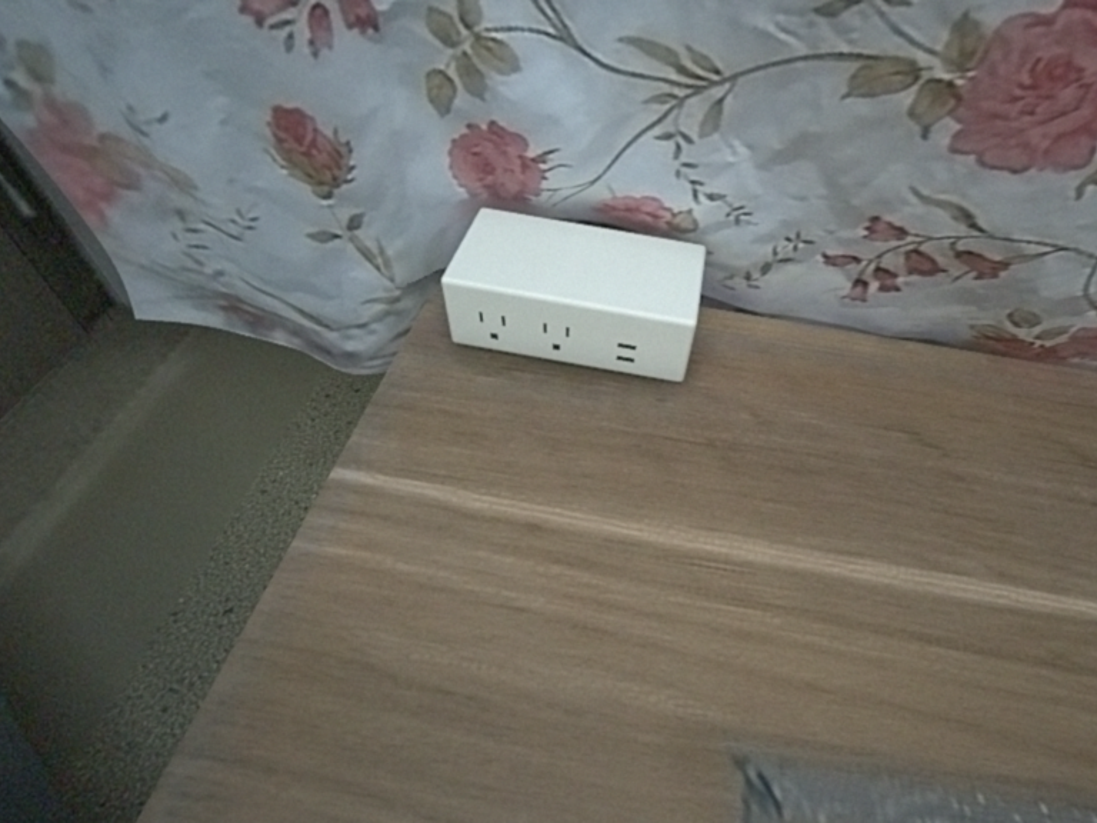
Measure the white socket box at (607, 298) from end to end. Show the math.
Real size: about 13.6 cm
Edges: (445, 271), (696, 314)
Apparent size = sqrt((696 - 445)^2 + (314 - 271)^2) = 255 px
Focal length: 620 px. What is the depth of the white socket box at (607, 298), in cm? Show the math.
Distance = focal length * real size / apparent size = 620 * 13.6 / 255 = 33.1 cm
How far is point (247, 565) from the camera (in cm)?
114.1
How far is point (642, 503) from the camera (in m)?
0.313
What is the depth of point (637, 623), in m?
0.274
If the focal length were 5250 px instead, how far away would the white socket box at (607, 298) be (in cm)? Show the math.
Distance = focal length * real size / apparent size = 5250 * 13.6 / 255 = 280.0 cm
